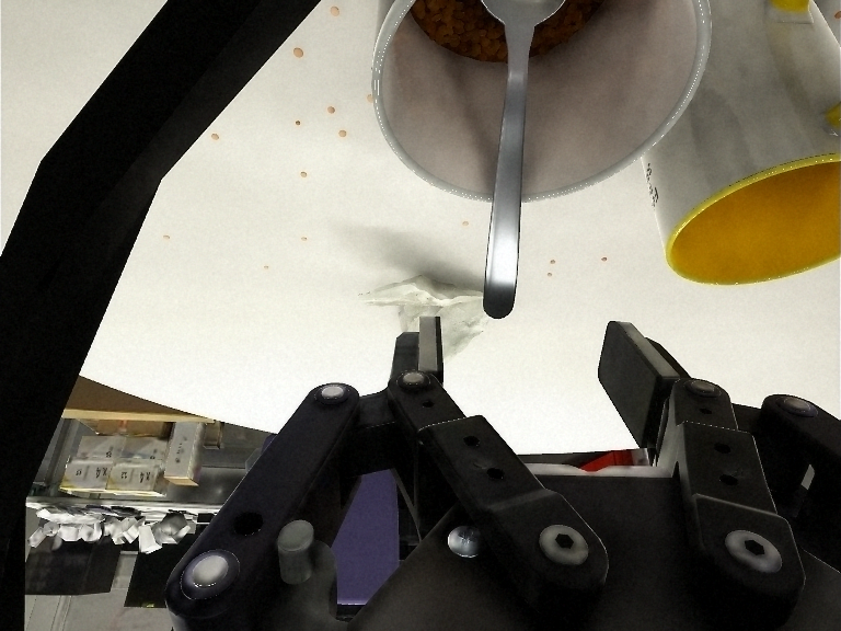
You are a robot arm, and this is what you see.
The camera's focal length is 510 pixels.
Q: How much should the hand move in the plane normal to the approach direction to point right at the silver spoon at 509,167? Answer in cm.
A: 0.2 to the left and 5.2 up
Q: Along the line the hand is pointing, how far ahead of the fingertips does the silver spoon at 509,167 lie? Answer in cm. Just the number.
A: 2.5
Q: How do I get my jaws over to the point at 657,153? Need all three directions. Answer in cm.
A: 6.8 to the right, 5.1 up and 7.4 forward
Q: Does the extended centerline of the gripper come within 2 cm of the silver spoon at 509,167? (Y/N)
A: N
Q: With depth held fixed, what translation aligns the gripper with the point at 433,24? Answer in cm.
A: 2.8 to the left and 9.7 up
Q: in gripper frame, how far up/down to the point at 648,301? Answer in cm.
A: 9.8 down
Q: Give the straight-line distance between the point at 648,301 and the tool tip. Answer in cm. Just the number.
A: 33.3
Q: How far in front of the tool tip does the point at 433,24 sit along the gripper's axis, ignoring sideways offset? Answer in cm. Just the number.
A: 6.2
